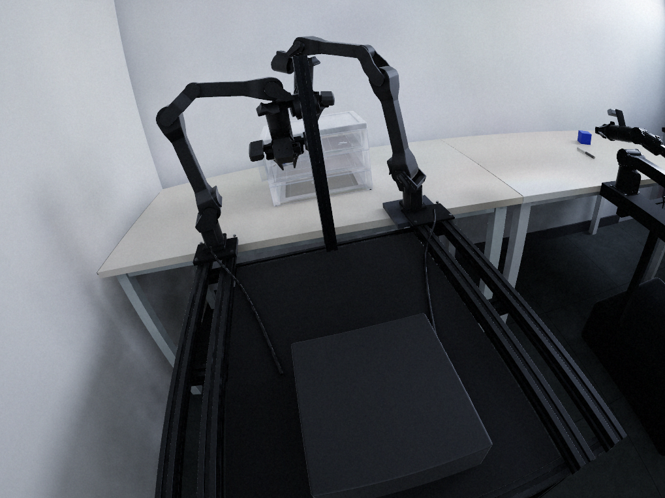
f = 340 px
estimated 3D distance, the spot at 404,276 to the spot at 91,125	46 inches.
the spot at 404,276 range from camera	30 inches.
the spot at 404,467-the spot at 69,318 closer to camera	The spot at 404,467.
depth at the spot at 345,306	28 inches.
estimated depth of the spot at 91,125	38 inches.
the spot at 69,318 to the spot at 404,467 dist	38 inches.
